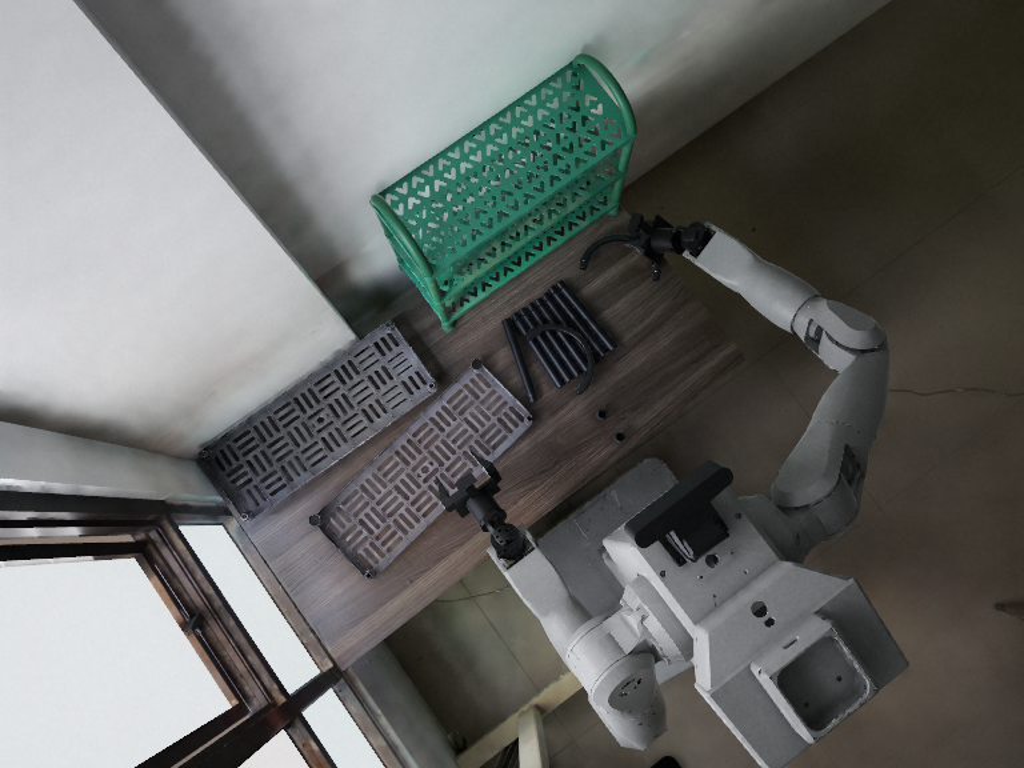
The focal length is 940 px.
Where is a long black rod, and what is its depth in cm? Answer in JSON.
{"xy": [595, 327], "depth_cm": 225.1}
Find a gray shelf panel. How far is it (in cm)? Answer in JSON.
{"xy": [231, 488], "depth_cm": 217.4}
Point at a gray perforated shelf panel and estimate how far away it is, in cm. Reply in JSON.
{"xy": [431, 408], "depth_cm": 224.1}
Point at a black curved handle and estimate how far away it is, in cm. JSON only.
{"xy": [566, 330], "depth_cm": 222.7}
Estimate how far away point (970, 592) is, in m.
2.917
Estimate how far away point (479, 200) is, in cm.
186.6
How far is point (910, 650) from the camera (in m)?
2.891
